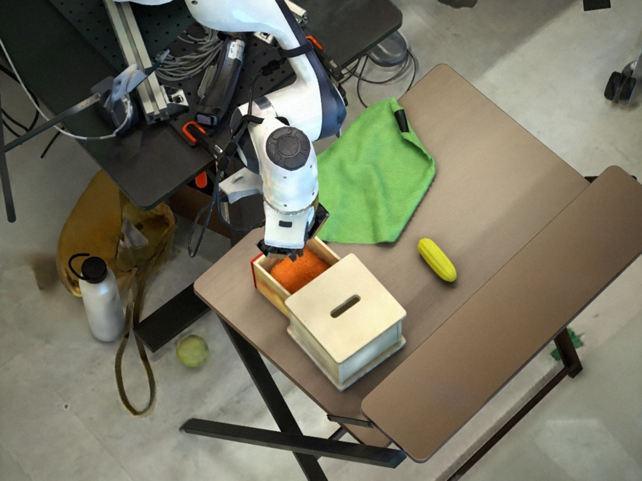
Euclidean distance the flask at (97,280) to the yellow corn at (432,257): 0.80 m
farther from viewpoint the wooden box at (355,323) vs the flask at (97,280): the flask
measured distance the green cloth at (355,180) to the wooden box at (355,323): 0.34 m
range to the tennis ball at (198,347): 5.06 m
3D distance between the tennis ball at (198,347) and the spot at (251,99): 1.16 m
measured depth of the green cloth at (355,180): 4.49 m
sensor-to-spot at (159,62) distance: 4.43 m
the spot at (474,178) to the spot at (74,109) dist: 0.71 m
